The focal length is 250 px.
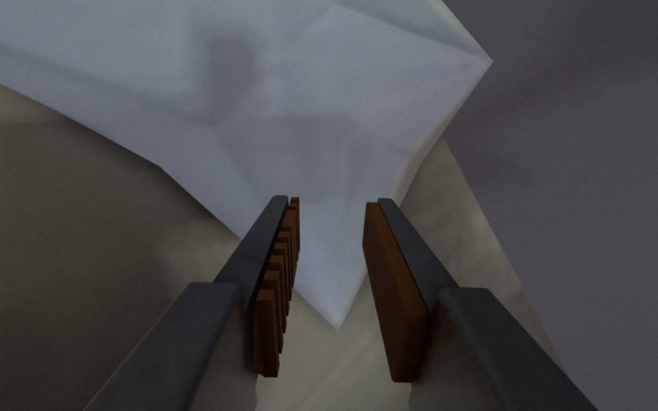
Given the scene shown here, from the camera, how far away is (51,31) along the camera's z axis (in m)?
0.09

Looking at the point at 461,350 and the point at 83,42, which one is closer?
the point at 461,350

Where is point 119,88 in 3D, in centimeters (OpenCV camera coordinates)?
(-8.5, -4.7, 10.3)

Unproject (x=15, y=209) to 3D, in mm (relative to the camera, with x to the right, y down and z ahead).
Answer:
(-113, 1, 92)

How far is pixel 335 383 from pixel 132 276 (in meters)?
0.11

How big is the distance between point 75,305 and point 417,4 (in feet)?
0.76

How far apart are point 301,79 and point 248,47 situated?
0.104 feet

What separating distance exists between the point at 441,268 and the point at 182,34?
14.6 cm

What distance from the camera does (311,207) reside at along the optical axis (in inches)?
5.40

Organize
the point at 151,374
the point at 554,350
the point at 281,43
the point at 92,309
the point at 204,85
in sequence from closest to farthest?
the point at 151,374, the point at 92,309, the point at 204,85, the point at 281,43, the point at 554,350

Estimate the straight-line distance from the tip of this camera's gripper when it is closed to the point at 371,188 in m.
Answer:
0.08

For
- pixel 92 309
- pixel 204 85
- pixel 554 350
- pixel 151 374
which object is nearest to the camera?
pixel 151 374

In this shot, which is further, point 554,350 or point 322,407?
point 554,350

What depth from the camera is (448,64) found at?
0.552ft

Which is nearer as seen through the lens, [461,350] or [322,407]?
[461,350]

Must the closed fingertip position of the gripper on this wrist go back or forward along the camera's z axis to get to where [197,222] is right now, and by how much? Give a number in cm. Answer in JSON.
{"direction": "forward", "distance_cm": 4.4}

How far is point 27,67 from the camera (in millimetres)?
86

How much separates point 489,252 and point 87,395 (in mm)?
234

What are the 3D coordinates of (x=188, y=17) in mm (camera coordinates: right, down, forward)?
(-67, -89, 121)

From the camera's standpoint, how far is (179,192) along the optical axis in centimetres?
11.4

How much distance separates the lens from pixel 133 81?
10.6 cm

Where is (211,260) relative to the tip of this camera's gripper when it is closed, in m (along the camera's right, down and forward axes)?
(-0.054, 0.020, 0.044)

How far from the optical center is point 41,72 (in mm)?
87

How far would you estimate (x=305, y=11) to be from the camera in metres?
0.15

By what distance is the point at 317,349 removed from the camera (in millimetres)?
128

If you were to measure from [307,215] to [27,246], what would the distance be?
0.351 feet

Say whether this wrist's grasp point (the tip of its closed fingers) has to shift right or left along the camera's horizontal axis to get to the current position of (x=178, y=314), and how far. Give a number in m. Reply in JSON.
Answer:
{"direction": "left", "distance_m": 0.016}
